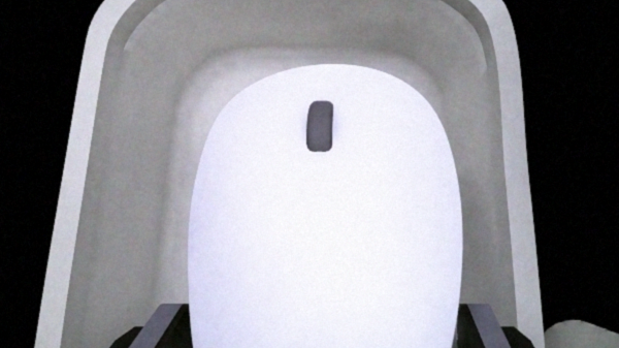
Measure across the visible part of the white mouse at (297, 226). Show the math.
Actual size ≈ 5.8 cm
Edge pixels: (188, 226), (462, 226)
Apparent size = 462 - 188 = 274 px
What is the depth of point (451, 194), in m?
0.106
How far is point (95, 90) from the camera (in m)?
0.134
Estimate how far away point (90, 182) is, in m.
0.130
